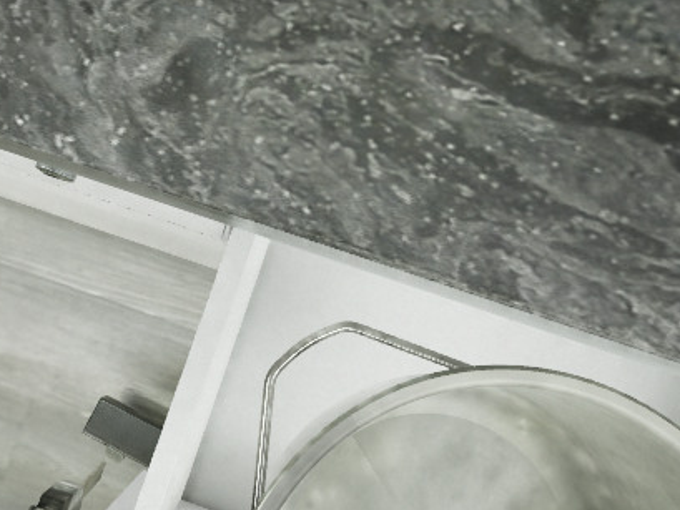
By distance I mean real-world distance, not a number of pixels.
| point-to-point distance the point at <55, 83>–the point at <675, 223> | 0.226 m |
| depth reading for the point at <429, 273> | 0.190 m |
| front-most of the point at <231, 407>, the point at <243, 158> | the point at <243, 158> |
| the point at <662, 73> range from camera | 0.207 m |
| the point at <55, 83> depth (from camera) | 0.184 m |
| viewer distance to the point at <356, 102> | 0.195 m |
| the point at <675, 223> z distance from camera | 0.201 m |
